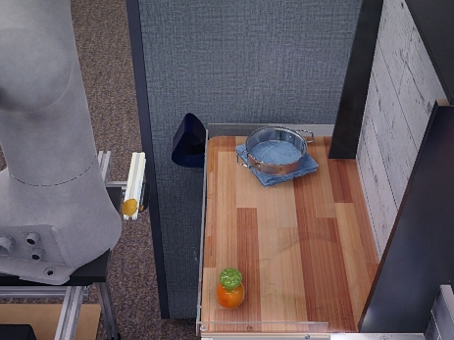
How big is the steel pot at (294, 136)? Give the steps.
True span ~ 9.8 cm
Edge pixels: (245, 145), (303, 155)
Span in pixels = sqrt((303 - 245)**2 + (155 - 145)**2) = 59 px
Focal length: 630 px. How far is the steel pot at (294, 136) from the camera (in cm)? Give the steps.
Distance = focal length * true span / span in pixels = 630 * 9.8 / 59 = 104.6 cm
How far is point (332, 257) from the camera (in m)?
0.881
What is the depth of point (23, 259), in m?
0.836
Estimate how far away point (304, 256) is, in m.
0.882
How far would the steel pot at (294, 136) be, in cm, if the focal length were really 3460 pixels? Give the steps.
Distance = focal length * true span / span in pixels = 3460 * 9.8 / 59 = 574.7 cm
